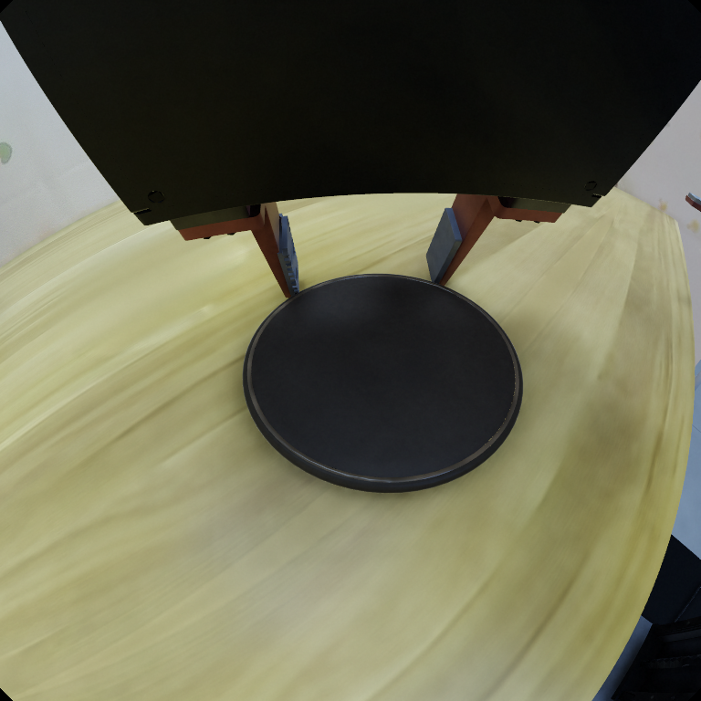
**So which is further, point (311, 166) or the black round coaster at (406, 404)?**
the black round coaster at (406, 404)

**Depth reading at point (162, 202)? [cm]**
6.9 cm

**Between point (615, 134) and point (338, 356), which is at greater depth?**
point (338, 356)

